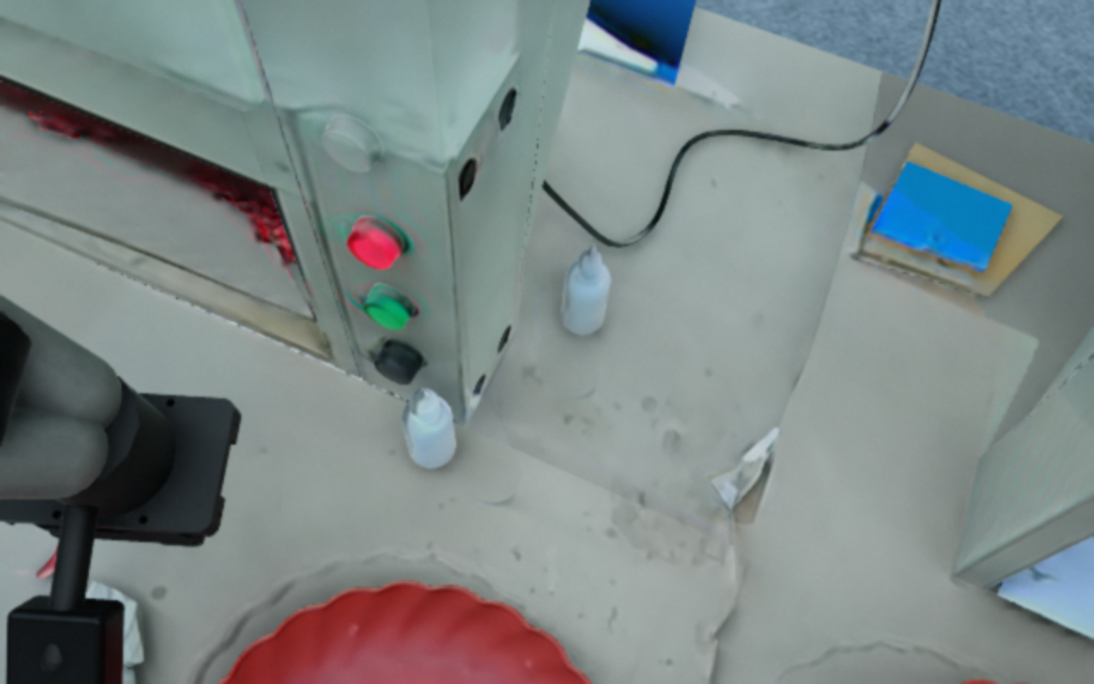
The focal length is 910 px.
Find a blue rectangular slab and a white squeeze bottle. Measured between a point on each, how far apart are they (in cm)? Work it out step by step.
Blue rectangular slab: at (920, 219), depth ≈ 73.1 cm
White squeeze bottle: at (583, 317), depth ≈ 66.1 cm
Offset across the image ≈ 28.4 cm
Depth offset = 73.1 - 66.1 = 7.0 cm
Distance = √(offset across the image² + depth offset²) = √(28.4² + 7.0²) = 29.2 cm
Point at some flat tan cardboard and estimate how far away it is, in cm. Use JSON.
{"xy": [1021, 240], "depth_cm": 73.5}
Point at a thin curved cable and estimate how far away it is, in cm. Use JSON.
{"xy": [922, 53], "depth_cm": 54.5}
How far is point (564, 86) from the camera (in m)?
0.54
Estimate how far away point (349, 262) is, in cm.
51.0
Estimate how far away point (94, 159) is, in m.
0.72
